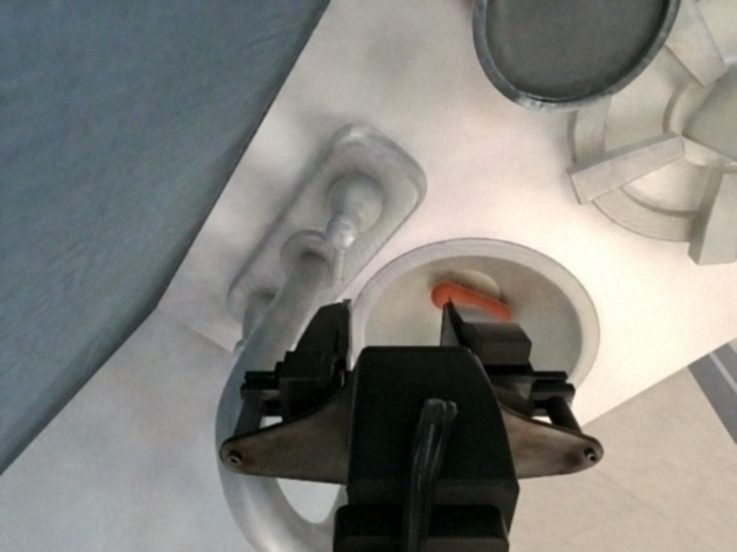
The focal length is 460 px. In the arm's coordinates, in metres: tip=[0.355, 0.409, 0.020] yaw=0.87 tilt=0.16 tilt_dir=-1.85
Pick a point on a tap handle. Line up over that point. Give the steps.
Tap handle: at (347, 213)
Spot straight below the gripper: (413, 214)
Gap right in the image ~ -0.029 m
Gap up in the image ~ 0.021 m
Image right, in the arm's axes = (cos(yaw), sin(yaw)) = (cos(0.87), sin(0.87)) = (0.645, 0.764)
Image up, in the arm's axes = (-sin(yaw), cos(yaw)) = (-0.764, 0.645)
Move = gap right * image right + gap up * image up = -0.029 * (0.645, 0.764) + 0.021 * (-0.764, 0.645) = (-0.035, -0.009) m
Goal = tip + move = (0.355, 0.409) + (-0.035, -0.009) = (0.320, 0.400) m
Distance to move = sqrt((-0.035)**2 + (-0.009)**2) = 0.036 m
Lined up before the move (within 0.02 m)? 0.036 >= 0.02, so no
